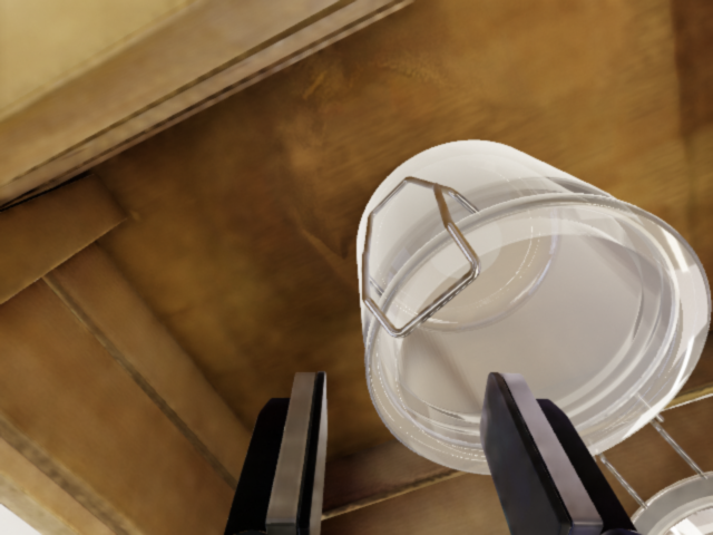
Camera frame vertical offset sign from the tool axis for pixel <702, 439>: Down.
pixel <150, 147> in-plane end effector correction: Left by 3.7 inches, then up by 1.8 inches.
fingertips nearer the clear glass jar at <499, 287> or pixel <157, 271>: The clear glass jar at <499, 287>.
pixel <702, 439> lateral offset relative to the gripper: Right by 5.3 inches.
tool tip to pixel <702, 439> along axis: 1.9 inches.
